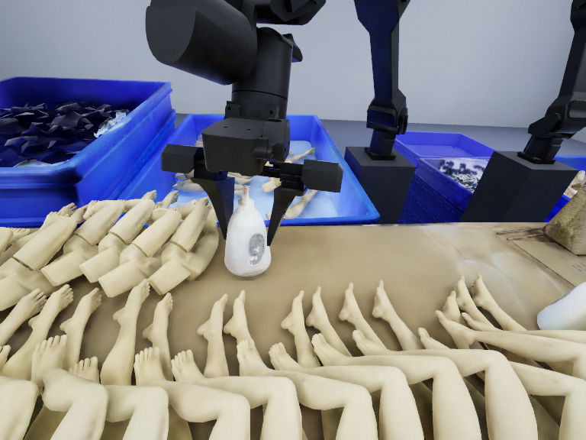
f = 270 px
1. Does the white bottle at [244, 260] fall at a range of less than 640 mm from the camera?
Yep
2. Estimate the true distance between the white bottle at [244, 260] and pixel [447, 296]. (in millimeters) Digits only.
238
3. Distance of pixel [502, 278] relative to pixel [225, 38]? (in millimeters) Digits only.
407
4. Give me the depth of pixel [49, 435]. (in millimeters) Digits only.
167
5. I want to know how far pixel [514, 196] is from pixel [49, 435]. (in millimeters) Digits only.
979
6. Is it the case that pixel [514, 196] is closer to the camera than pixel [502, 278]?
Nope
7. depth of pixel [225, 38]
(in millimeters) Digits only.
192
